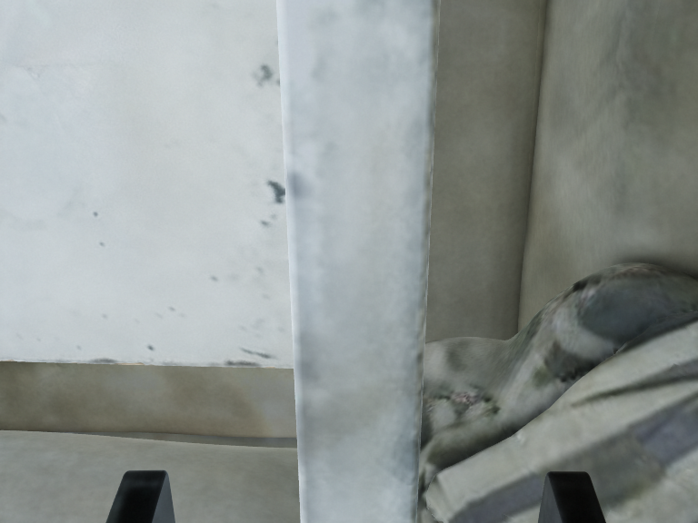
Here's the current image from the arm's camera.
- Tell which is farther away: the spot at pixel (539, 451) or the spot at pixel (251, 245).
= spot at pixel (539, 451)
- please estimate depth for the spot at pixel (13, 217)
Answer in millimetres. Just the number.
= 388
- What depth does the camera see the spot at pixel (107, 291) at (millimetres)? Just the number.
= 405
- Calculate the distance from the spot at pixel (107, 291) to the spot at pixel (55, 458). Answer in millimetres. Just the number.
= 179
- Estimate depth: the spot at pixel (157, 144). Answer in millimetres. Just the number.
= 367
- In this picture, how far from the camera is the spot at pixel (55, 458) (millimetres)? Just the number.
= 525
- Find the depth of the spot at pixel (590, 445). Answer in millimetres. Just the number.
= 440
